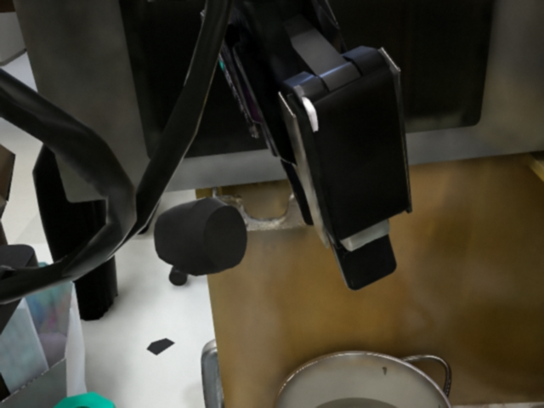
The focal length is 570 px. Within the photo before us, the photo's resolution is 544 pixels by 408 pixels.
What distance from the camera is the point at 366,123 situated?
0.149 meters

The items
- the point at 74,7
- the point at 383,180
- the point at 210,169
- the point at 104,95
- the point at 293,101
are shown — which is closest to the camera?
the point at 293,101

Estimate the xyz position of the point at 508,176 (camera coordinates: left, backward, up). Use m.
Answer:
(-0.164, -0.392, 0.019)

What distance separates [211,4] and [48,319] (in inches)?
52.38

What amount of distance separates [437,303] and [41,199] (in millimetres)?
1137

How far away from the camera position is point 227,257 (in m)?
0.125

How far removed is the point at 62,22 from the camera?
29.6 cm

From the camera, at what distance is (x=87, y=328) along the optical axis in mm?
1492

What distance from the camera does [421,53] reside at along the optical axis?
326 millimetres

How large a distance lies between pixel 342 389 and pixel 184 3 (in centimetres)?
32.8

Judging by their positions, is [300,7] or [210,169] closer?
[300,7]

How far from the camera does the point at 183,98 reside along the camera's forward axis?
9.6cm

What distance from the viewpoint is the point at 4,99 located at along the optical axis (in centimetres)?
6.6

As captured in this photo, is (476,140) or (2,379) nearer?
(476,140)

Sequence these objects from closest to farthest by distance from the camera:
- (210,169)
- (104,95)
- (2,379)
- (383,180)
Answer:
1. (383,180)
2. (104,95)
3. (210,169)
4. (2,379)

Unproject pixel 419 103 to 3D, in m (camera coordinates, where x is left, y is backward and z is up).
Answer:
(-0.089, -0.341, 0.061)

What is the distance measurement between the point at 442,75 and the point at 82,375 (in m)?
1.094

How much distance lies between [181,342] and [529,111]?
47.48 inches

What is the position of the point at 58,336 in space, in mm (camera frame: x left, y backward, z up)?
(484, -1282, -299)

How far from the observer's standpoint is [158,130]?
0.330 m

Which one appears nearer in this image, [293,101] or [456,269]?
[293,101]

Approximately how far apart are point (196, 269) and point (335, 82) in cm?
5.9

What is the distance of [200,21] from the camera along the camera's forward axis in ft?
0.995
